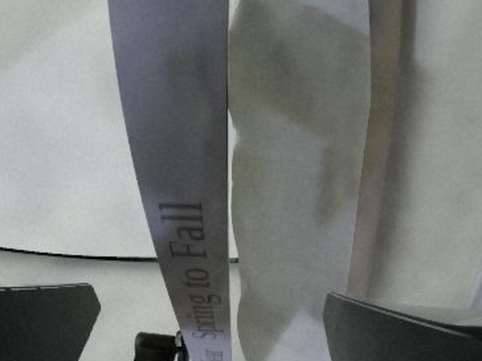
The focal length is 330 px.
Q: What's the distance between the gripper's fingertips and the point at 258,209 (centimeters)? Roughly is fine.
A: 5 cm.
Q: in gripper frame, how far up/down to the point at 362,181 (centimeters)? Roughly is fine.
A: Up: 3 cm.
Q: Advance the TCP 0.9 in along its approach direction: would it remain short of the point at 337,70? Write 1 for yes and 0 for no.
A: 1
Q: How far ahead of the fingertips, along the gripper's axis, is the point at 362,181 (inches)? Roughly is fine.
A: 1 in.
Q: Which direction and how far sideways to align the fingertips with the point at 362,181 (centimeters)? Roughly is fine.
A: Right: 5 cm.
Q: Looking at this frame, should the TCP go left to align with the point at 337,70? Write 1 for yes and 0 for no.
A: 0
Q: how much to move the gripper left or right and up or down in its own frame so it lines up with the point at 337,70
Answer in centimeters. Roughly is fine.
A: Right: 4 cm / up: 6 cm.
